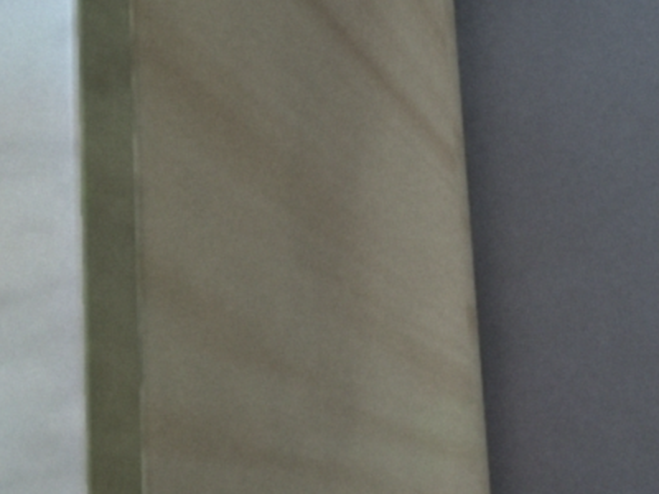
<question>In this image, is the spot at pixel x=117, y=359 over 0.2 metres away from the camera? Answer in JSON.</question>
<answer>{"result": false}</answer>
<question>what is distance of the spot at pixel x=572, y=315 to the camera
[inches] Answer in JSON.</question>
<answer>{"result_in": 12.9}</answer>
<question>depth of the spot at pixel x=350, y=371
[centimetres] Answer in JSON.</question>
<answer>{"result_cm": 21.8}</answer>
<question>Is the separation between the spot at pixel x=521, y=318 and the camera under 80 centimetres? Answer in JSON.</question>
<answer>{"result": true}</answer>
